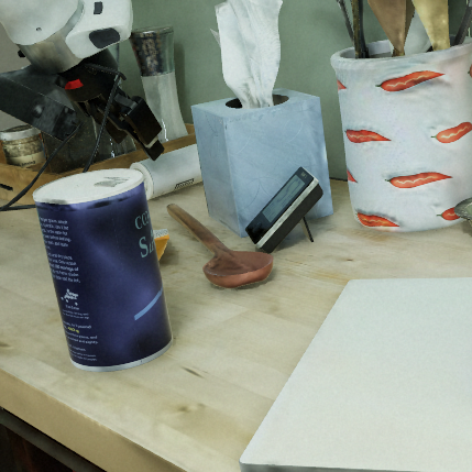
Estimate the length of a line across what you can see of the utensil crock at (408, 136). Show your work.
Actual size ≈ 17.5 cm
Endpoints: (403, 56), (415, 231)
Size in pixels = √((415 − 403)² + (231 − 56)²) = 175 px
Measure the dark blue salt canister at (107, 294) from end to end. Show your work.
Actual size ≈ 15.8 cm
Endpoints: (85, 172), (122, 369)
Size in pixels = √((122 − 85)² + (369 − 172)²) = 200 px
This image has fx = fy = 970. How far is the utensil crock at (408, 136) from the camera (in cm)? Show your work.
Depth = focal length × actual size ÷ size in pixels = 970 × 17.5 ÷ 175 = 97.0 cm
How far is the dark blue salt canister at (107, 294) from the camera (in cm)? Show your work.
Depth = focal length × actual size ÷ size in pixels = 970 × 15.8 ÷ 200 = 76.6 cm
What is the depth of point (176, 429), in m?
0.651
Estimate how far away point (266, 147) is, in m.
1.016
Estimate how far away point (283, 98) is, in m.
1.115
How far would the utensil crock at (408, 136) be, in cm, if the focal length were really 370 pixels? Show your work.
Depth = focal length × actual size ÷ size in pixels = 370 × 17.5 ÷ 175 = 37.0 cm
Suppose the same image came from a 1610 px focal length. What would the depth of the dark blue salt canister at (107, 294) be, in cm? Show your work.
Depth = focal length × actual size ÷ size in pixels = 1610 × 15.8 ÷ 200 = 127.2 cm
